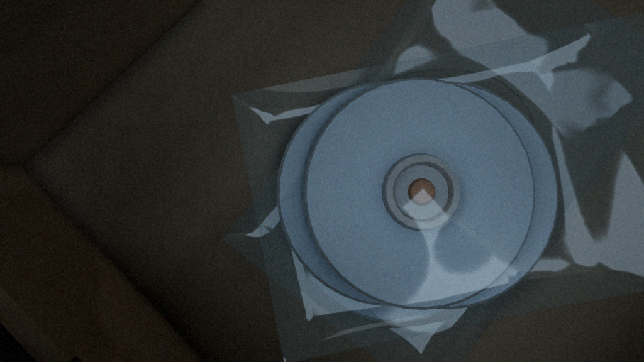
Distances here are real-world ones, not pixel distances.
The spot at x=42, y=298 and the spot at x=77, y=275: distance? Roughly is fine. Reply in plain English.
About 3 centimeters.
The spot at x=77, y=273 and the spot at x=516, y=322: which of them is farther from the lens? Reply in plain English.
It would be the spot at x=516, y=322.
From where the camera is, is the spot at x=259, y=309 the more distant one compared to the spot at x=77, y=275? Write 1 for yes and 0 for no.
1
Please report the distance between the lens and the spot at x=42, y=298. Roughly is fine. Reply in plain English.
14 centimeters from the camera.
